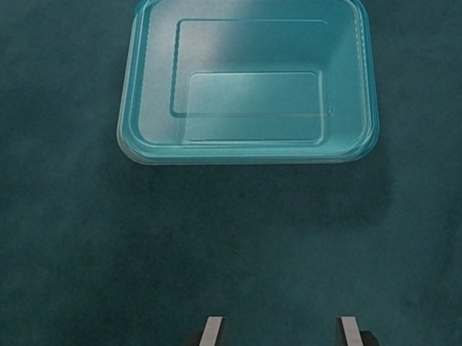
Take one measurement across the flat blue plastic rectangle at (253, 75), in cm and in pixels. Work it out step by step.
True size ≈ 14.0 cm
Edge pixels: (129, 75), (374, 75)
Size in pixels = 374 − 129 = 245 px
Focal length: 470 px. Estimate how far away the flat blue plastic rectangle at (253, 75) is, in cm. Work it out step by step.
Depth = focal length × true size ÷ size in pixels = 470 × 14.0 ÷ 245 = 26.9 cm
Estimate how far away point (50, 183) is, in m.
0.305
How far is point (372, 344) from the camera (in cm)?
16.6
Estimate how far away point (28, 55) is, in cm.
34.4
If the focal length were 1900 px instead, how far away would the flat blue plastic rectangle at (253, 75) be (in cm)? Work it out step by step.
Depth = focal length × true size ÷ size in pixels = 1900 × 14.0 ÷ 245 = 108.6 cm
